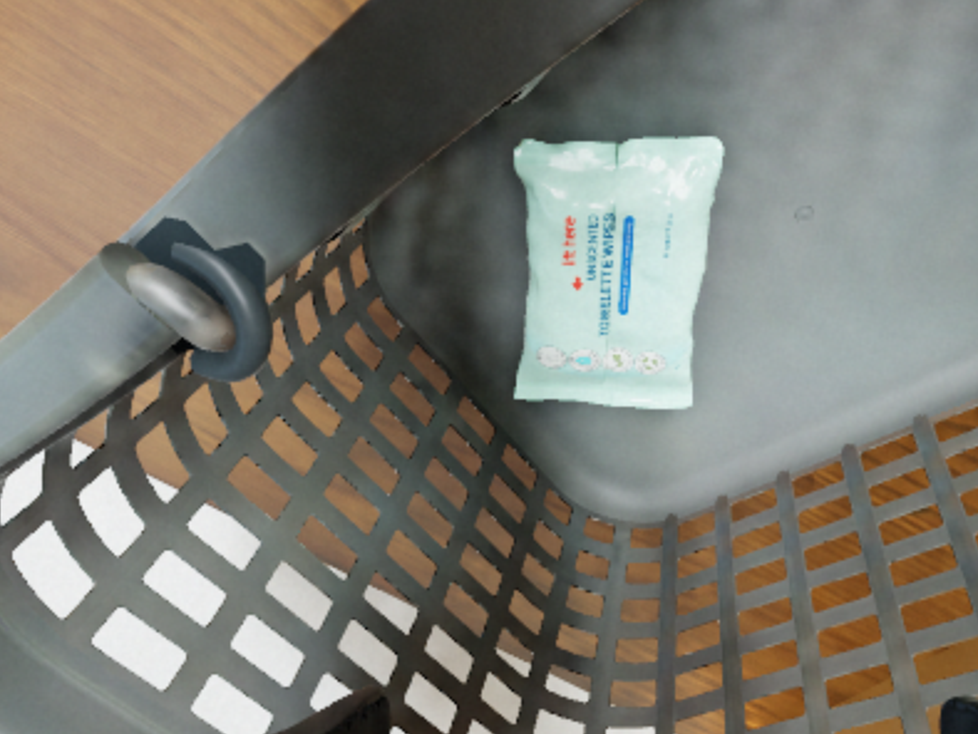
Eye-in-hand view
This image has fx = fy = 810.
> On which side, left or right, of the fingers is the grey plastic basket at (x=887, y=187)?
right
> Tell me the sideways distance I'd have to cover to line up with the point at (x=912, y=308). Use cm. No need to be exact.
13 cm to the right
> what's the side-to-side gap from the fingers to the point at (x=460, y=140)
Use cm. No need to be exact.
7 cm to the left
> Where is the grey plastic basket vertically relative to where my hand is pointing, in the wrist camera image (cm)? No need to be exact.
10 cm up
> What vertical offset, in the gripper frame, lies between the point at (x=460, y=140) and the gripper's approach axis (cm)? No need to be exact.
12 cm up
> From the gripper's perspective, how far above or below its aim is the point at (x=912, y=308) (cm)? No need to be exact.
5 cm up
